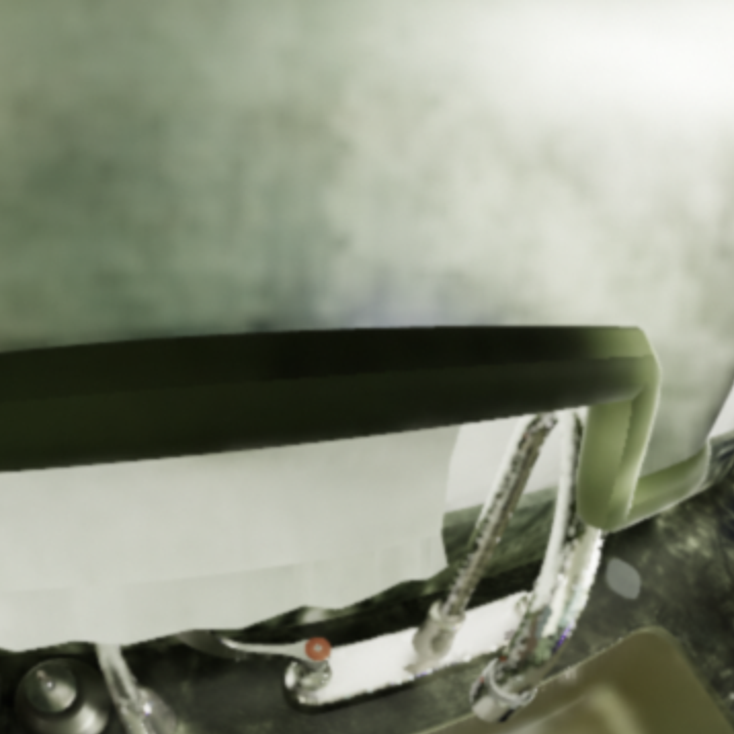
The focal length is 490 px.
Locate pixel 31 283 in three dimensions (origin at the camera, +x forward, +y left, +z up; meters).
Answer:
(0.030, 0.025, 0.007)

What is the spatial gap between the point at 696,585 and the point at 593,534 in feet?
1.666

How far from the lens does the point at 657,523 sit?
556 mm

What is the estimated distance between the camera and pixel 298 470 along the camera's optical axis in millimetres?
103

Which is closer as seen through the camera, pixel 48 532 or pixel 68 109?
pixel 68 109

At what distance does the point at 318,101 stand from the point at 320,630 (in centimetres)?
42.4

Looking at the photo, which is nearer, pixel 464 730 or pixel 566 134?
pixel 566 134

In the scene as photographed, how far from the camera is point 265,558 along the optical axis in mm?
100

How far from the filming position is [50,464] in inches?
1.29

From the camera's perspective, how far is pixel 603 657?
0.434 metres

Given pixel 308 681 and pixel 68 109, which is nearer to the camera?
pixel 68 109

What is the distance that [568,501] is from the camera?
14.5cm

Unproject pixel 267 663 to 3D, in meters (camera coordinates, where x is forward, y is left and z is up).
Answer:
(0.341, 0.075, -0.238)

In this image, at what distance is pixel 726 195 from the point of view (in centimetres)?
5.8

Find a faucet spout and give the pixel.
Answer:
(568, 587)

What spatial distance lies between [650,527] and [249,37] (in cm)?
68.3

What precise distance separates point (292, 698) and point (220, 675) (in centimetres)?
6.4

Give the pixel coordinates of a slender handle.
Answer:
(220, 644)

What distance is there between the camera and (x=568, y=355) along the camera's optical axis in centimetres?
5.1
